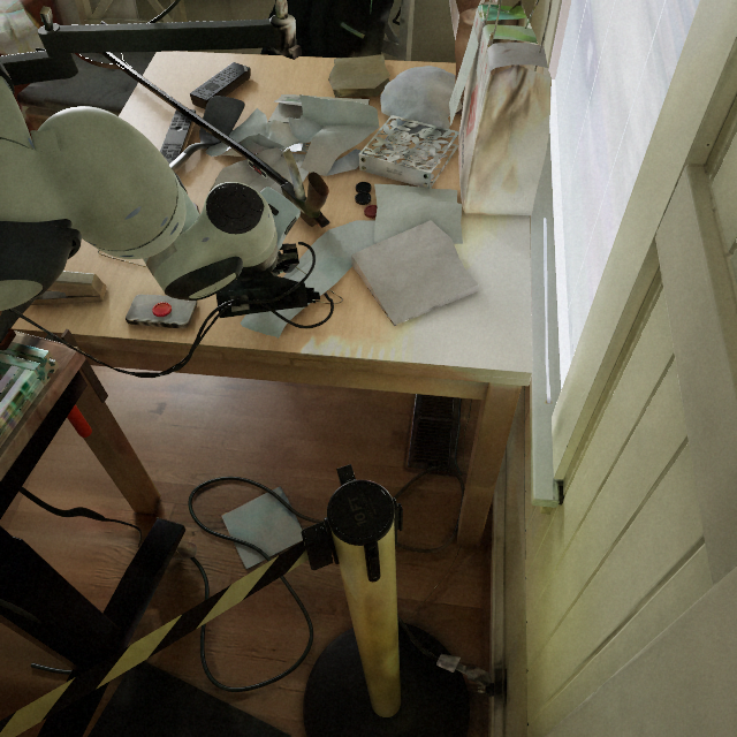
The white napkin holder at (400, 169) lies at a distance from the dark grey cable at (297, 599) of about 100 centimetres.
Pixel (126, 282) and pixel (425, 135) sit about 66 centimetres from each other.
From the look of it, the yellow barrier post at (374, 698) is 126 centimetres from the camera.
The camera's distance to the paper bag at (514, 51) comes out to 109 centimetres.
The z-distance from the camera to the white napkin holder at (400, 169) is 134 centimetres.
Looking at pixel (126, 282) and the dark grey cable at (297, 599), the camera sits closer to pixel (126, 282).
